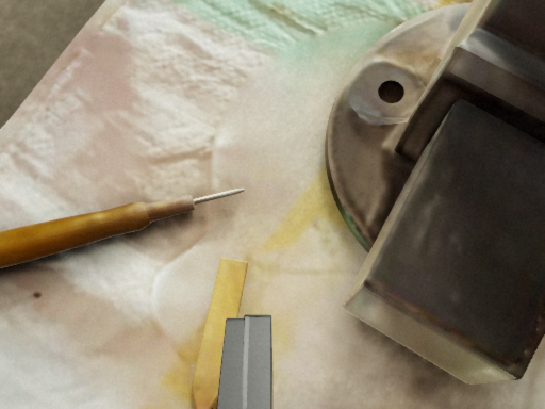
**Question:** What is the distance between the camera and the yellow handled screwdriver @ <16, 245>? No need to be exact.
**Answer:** 25 centimetres

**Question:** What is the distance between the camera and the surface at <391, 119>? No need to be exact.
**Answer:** 28 centimetres

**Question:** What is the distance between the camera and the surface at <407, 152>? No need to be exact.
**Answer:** 25 centimetres

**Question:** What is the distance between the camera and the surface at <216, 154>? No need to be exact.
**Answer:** 28 centimetres

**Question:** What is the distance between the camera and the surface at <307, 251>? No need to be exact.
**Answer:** 27 centimetres

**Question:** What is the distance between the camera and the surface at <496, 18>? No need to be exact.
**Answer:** 19 centimetres

